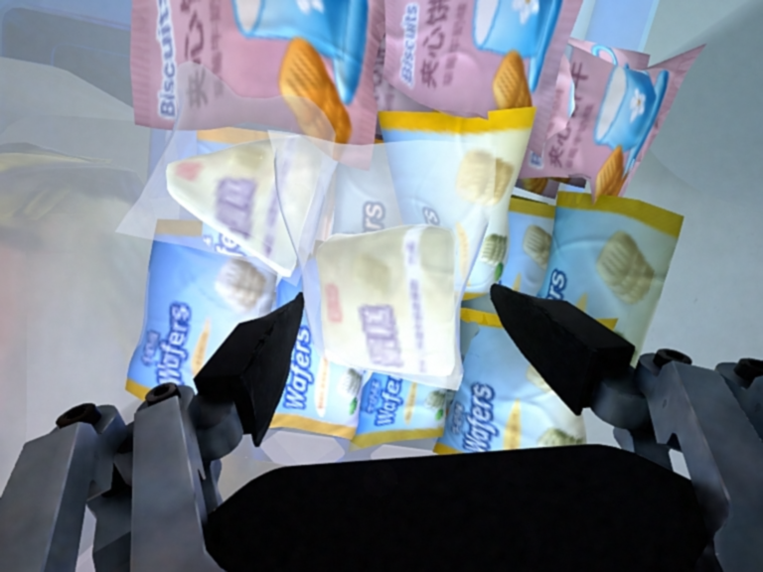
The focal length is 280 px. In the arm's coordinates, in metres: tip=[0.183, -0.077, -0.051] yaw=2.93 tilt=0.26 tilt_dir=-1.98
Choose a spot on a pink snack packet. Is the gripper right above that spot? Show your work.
Pink snack packet: at (610, 143)
Where the gripper would land: (388, 283)
Error right in the image: about 0.114 m
Error up in the image: about 0.065 m
Image right, in the arm's axes = (cos(yaw), sin(yaw)) = (cos(2.93), sin(2.93)) = (-0.978, 0.210)
Image up, in the arm's axes = (-sin(yaw), cos(yaw)) = (-0.210, -0.978)
Move = error right * image right + error up * image up = 0.114 * (-0.978, 0.210) + 0.065 * (-0.210, -0.978) = (-0.125, -0.040) m
New position = tip + move = (0.183, -0.077) + (-0.125, -0.040) = (0.058, -0.117) m
Length of the move = sqrt((-0.125)^2 + (-0.040)^2) = 0.131 m
Lined up (within 0.02 m)? 0.131 >= 0.02, so no
